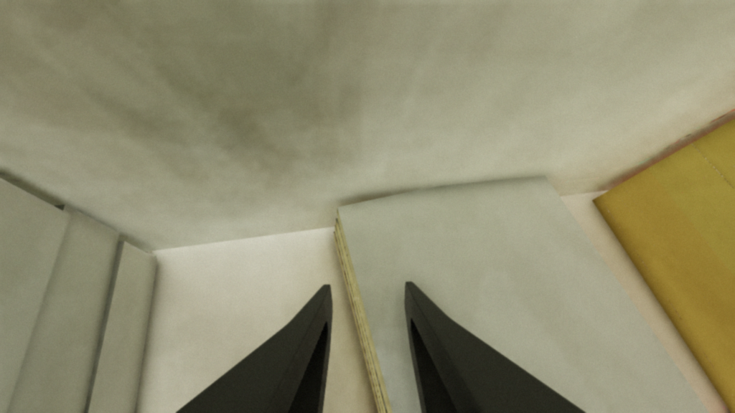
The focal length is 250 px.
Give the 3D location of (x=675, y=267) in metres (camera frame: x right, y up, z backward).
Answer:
(0.240, -0.048, -0.199)

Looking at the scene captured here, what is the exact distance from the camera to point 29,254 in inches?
3.71

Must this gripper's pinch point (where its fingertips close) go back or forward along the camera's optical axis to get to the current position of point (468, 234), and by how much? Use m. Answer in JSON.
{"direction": "forward", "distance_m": 0.047}

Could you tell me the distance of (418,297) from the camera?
0.298 feet

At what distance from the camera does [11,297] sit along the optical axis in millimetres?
87

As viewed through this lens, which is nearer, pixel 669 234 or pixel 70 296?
pixel 70 296

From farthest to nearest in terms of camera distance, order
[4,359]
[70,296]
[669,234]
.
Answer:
[669,234]
[70,296]
[4,359]

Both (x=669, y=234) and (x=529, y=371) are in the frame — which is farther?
(x=669, y=234)

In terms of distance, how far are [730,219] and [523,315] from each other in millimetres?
167

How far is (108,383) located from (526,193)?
0.262 metres

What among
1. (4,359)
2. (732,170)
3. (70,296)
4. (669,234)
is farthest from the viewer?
(669,234)

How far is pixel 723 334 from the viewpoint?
0.179 metres

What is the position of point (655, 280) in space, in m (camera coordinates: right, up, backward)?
(0.239, -0.062, -0.211)

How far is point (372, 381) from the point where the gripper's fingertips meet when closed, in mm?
76

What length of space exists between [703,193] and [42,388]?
1.237 ft

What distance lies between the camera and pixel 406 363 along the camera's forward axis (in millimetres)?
123

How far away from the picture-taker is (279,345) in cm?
6.4

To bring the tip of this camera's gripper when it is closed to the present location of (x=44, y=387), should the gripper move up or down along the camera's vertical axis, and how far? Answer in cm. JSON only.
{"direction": "down", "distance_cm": 3.0}

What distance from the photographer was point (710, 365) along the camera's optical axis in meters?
0.186

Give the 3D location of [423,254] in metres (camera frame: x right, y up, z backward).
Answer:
(0.033, -0.028, -0.150)

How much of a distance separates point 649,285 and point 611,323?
0.393ft

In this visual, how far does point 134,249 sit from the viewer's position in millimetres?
150

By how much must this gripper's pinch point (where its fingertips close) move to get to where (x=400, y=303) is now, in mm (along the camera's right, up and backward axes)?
(17, -13, -24)

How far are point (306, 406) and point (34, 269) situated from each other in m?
0.113

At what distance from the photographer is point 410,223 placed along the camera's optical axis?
0.158 m

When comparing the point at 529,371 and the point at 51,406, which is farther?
the point at 529,371

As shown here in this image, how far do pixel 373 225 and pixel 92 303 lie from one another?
142 millimetres
